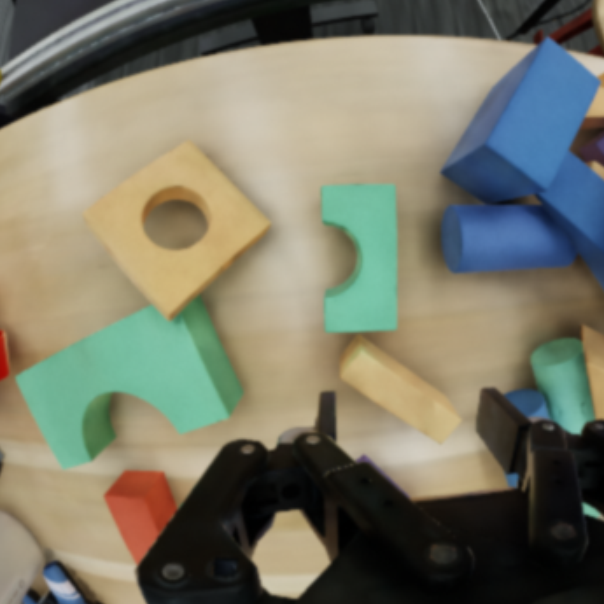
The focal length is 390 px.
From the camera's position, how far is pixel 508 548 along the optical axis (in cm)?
5.9

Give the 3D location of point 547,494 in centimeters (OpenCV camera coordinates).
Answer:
(5.2, 4.3, 6.5)

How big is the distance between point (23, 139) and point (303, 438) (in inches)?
12.13

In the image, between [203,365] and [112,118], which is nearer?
[203,365]

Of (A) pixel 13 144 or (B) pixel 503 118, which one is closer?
(B) pixel 503 118

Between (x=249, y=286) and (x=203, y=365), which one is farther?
(x=249, y=286)

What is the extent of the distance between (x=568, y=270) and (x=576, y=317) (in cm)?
3.5

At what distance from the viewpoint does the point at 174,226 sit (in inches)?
9.29

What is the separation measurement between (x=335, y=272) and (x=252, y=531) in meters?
0.161

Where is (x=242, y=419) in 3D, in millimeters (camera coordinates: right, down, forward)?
(-41, 78, 251)

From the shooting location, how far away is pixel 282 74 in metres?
0.216

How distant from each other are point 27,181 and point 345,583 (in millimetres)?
322

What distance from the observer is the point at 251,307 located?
23.9cm

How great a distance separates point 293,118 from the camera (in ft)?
0.720

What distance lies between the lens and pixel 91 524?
285 mm

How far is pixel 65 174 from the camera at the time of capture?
0.238m

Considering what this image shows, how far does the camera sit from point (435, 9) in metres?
1.084
